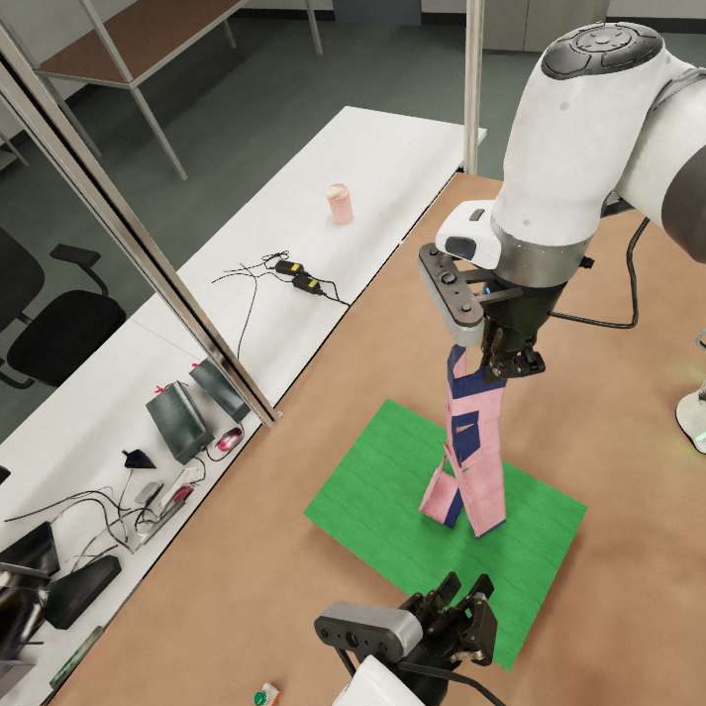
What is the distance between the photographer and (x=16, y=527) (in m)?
1.257

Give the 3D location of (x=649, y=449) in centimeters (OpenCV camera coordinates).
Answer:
(69.9, 22.7, 106.4)

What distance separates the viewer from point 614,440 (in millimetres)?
1090

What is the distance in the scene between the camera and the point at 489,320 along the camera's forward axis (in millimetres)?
506

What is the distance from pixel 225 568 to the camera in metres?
1.084

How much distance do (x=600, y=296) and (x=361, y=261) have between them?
761mm

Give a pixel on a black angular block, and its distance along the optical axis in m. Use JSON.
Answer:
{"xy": [69, 605], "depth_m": 1.069}

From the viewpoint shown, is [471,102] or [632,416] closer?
[632,416]

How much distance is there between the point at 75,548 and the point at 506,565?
1.102 meters

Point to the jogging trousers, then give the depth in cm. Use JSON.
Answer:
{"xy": [441, 491], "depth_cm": 99.7}

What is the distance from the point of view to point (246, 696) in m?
0.930

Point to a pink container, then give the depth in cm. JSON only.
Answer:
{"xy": [336, 198], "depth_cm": 162.7}

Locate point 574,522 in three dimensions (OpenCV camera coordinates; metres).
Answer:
(0.462, 0.354, 0.933)

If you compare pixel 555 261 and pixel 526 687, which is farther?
pixel 526 687

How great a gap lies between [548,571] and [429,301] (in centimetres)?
82.4

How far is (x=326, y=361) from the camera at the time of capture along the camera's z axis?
4.520 ft

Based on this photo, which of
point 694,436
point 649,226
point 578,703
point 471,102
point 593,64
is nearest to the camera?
point 593,64

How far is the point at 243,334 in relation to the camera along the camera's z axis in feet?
4.935

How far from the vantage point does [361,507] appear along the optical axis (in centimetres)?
103.1

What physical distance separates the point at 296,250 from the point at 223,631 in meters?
1.237
